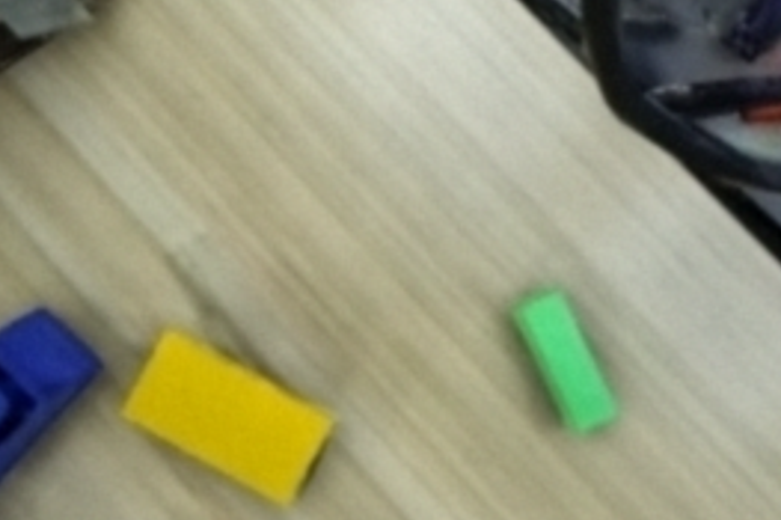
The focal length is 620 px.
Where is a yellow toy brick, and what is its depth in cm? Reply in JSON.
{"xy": [224, 393], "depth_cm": 20.4}
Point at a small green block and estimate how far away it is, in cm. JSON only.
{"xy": [562, 378], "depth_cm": 21.3}
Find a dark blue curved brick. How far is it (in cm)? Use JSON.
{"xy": [10, 364], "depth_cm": 21.0}
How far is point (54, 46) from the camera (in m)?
0.242
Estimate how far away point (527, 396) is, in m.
0.229
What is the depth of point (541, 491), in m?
0.227
